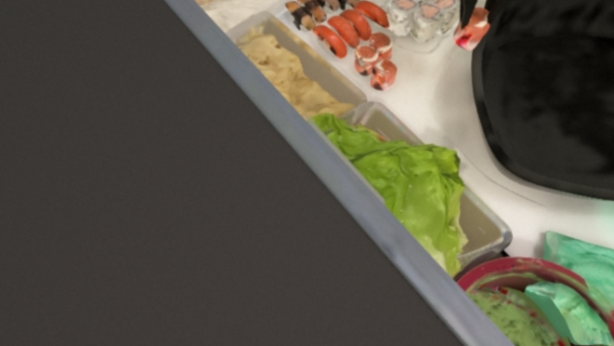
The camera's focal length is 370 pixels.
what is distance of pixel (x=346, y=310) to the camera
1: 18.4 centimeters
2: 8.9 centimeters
1
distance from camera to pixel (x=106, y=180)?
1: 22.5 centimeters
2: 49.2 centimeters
1
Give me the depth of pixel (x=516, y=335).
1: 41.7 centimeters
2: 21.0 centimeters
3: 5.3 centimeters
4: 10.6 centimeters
1
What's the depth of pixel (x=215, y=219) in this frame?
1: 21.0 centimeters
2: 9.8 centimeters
1
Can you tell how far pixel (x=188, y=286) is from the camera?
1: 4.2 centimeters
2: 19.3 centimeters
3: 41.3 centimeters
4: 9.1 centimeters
2
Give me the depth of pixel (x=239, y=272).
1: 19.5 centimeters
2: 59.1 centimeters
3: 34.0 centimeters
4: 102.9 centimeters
1
